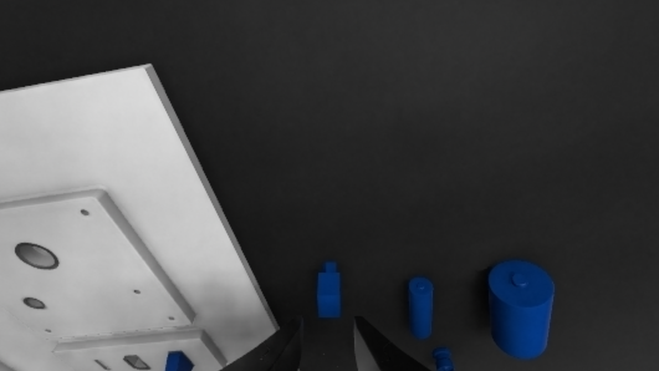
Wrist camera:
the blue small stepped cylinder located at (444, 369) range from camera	242 mm
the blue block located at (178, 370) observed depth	224 mm
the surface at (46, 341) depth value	241 mm
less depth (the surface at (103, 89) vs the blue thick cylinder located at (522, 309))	the surface at (103, 89)
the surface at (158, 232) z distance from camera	174 mm
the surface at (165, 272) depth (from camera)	192 mm
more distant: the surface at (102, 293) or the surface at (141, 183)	the surface at (102, 293)
